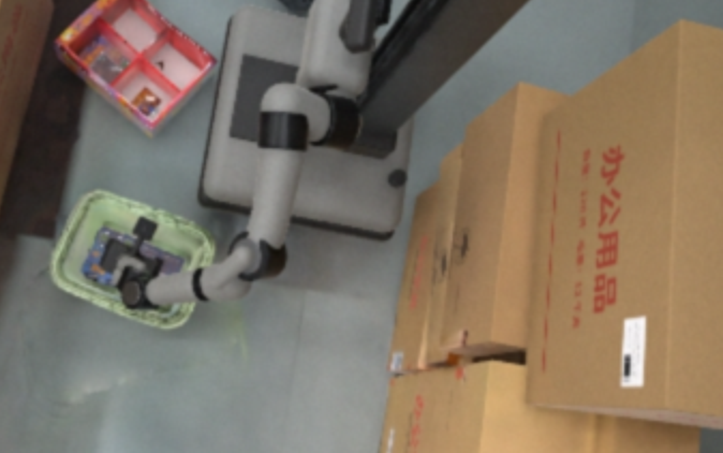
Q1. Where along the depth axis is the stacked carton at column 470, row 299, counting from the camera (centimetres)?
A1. 147 cm

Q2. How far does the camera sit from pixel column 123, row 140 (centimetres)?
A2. 188 cm

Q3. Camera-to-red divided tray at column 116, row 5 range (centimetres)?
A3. 186 cm

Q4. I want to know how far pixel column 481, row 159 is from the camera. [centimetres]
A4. 157 cm

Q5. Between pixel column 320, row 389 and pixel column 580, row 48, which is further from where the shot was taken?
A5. pixel column 580, row 48

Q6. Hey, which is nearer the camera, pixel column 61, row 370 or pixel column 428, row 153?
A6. pixel column 61, row 370

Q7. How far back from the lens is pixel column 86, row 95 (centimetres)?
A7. 187 cm

